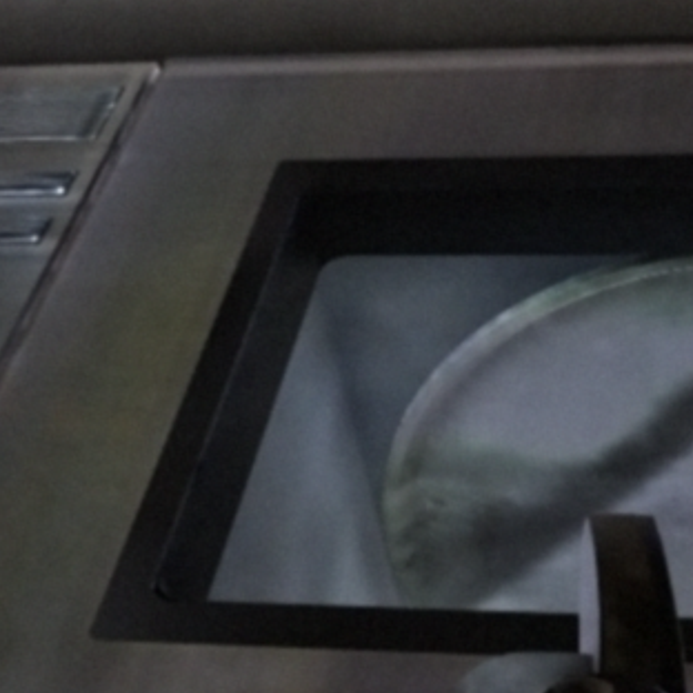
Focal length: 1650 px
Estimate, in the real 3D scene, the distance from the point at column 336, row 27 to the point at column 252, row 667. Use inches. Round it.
approximately 9 in
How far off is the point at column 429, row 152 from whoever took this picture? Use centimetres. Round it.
approximately 44 cm
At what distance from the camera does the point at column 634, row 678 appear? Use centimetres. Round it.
approximately 13 cm
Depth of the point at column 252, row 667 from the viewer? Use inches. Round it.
approximately 13 in
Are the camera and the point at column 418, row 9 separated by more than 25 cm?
yep
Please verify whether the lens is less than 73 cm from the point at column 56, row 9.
yep
